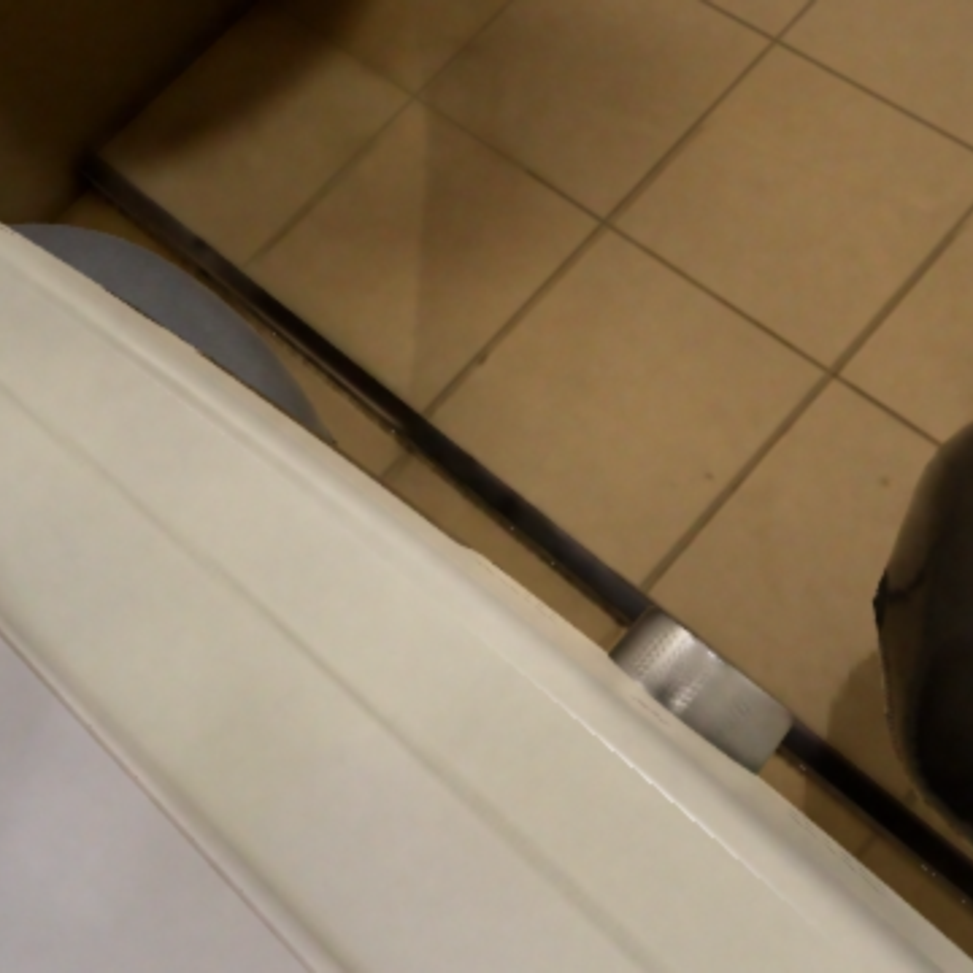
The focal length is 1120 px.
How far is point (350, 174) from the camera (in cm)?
132.2
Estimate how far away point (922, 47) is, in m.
1.246
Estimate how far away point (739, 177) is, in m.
1.229
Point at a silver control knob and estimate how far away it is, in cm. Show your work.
Location: (658, 666)
Edges: (627, 631), (776, 748)
Size in pixels = sqrt((776 - 627)^2 + (748 - 631)^2) = 189 px
Actual size: about 5.1 cm
Distance = focal length * actual size / size in pixels = 1120 * 5.1 / 189 = 30.2 cm
